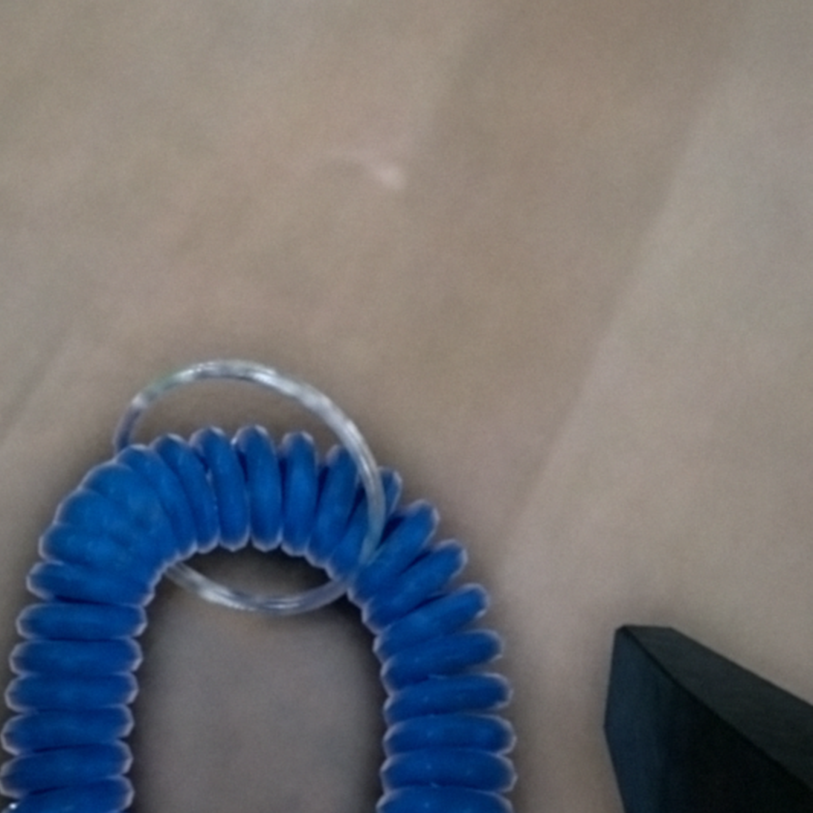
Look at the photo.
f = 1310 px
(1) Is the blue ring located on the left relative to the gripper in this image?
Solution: yes
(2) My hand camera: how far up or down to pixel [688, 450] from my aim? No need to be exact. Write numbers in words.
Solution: up by one centimetre
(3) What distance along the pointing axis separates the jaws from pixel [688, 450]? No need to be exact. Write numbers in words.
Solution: two centimetres
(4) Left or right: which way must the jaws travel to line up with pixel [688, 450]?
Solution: right
